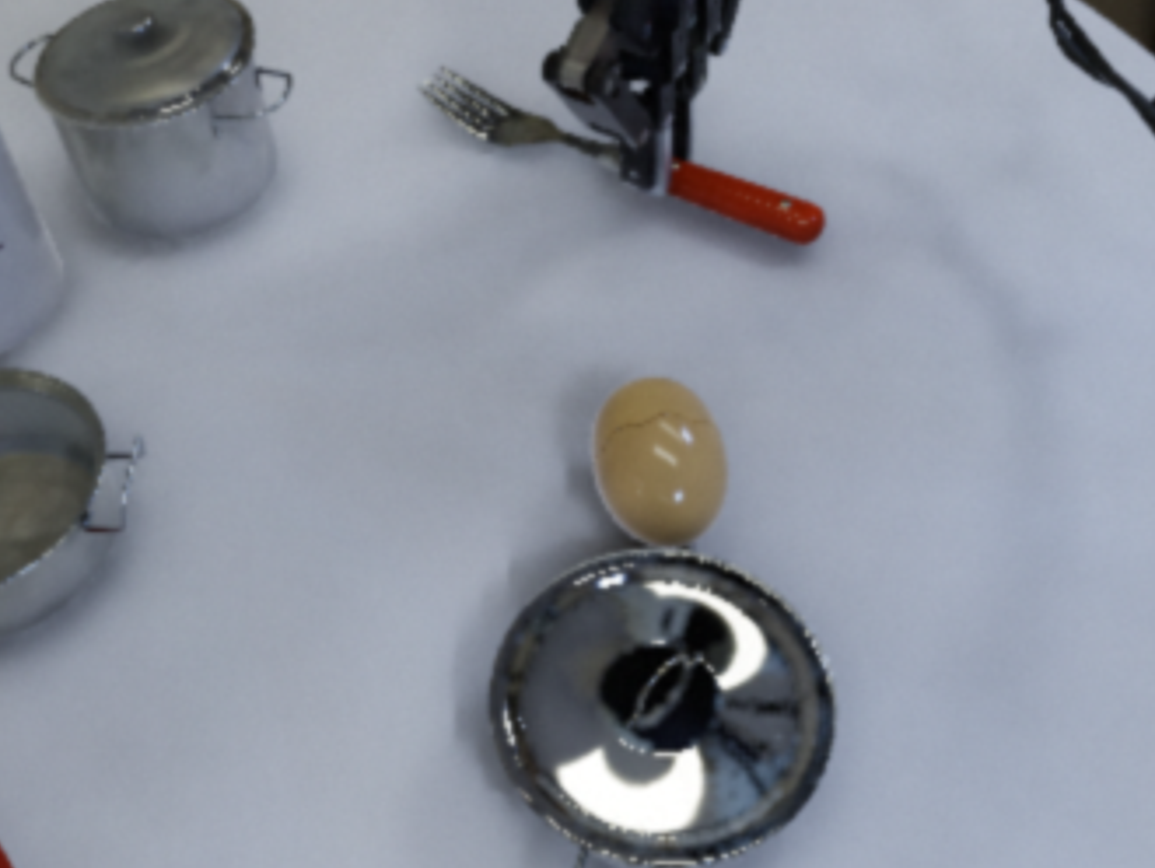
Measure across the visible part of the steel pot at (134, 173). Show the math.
True size ~ 8.8 cm
Edge pixels: (73, 174), (272, 126)
Apparent size = sqrt((272 - 73)**2 + (174 - 126)**2) = 205 px
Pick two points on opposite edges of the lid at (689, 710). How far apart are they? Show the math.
True size ~ 9.8 cm
Edge pixels: (490, 710), (833, 710)
Apparent size = 833 - 490 = 343 px
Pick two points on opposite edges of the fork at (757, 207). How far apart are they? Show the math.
True size ~ 6.5 cm
Edge pixels: (672, 179), (822, 229)
Apparent size = sqrt((822 - 672)**2 + (229 - 179)**2) = 158 px
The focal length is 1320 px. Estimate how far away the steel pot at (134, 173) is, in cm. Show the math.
Distance = focal length * true size / apparent size = 1320 * 8.8 / 205 = 56.7 cm
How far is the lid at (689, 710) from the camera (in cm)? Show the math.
Distance = focal length * true size / apparent size = 1320 * 9.8 / 343 = 37.7 cm
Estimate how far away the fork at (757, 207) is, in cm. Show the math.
Distance = focal length * true size / apparent size = 1320 * 6.5 / 158 = 54.3 cm
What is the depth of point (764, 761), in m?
0.372
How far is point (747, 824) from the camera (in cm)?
35.9
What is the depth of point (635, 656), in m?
0.395
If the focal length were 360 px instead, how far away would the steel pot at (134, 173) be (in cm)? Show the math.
Distance = focal length * true size / apparent size = 360 * 8.8 / 205 = 15.5 cm
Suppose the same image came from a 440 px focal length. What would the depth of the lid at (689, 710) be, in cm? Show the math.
Distance = focal length * true size / apparent size = 440 * 9.8 / 343 = 12.6 cm
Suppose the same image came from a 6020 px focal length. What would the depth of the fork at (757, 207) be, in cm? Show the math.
Distance = focal length * true size / apparent size = 6020 * 6.5 / 158 = 247.7 cm
